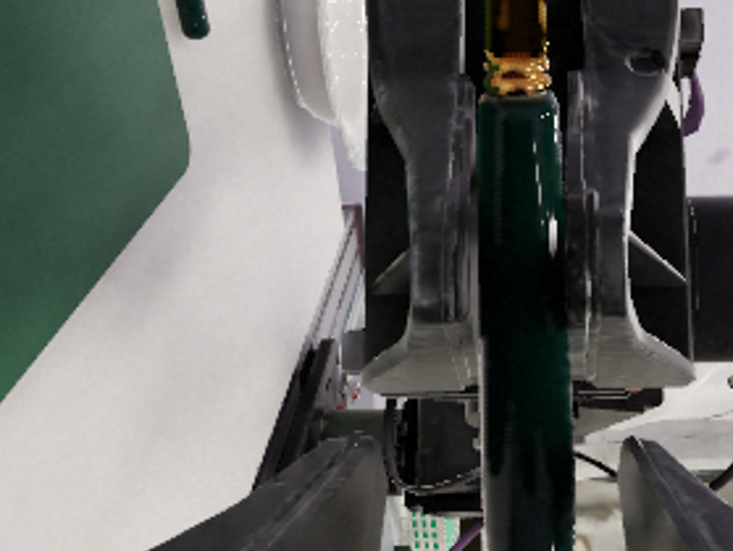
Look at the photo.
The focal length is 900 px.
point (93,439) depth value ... 364 millimetres
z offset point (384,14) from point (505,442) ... 67 millimetres
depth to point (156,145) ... 430 millimetres
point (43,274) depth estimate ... 332 millimetres
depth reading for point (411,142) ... 154 millimetres
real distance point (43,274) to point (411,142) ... 213 millimetres
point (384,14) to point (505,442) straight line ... 106 millimetres
